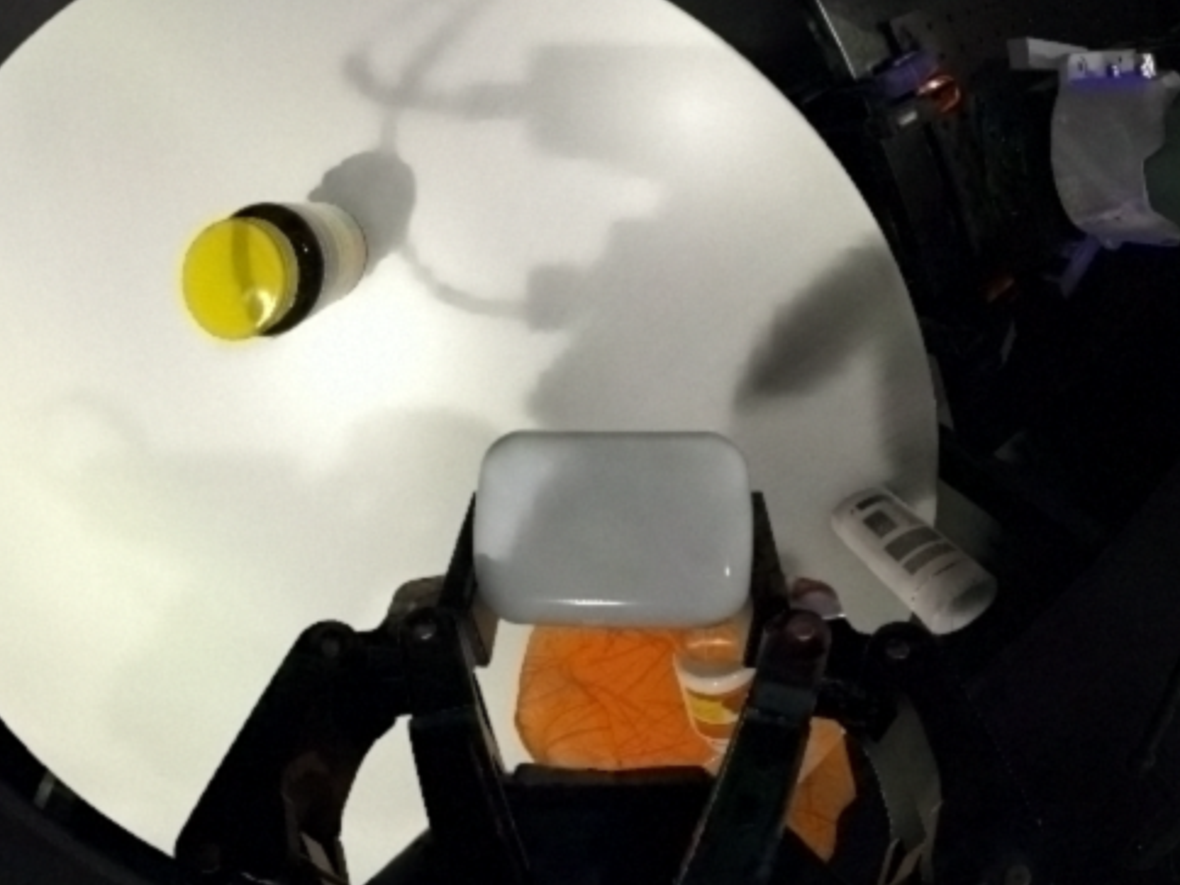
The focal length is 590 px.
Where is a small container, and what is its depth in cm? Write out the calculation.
Location: (542, 515)
Edge pixels: (473, 527), (753, 531)
Size in the image = √((753 − 473)² + (531 − 527)²) = 280 px
True size ≈ 5.6 cm
Depth = focal length × true size / size in the image = 590 × 5.6 / 280 = 11.8 cm
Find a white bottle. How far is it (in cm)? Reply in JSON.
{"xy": [903, 547], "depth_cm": 30.7}
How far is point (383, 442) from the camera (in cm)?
29.0
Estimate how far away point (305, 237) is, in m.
0.176
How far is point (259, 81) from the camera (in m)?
0.214
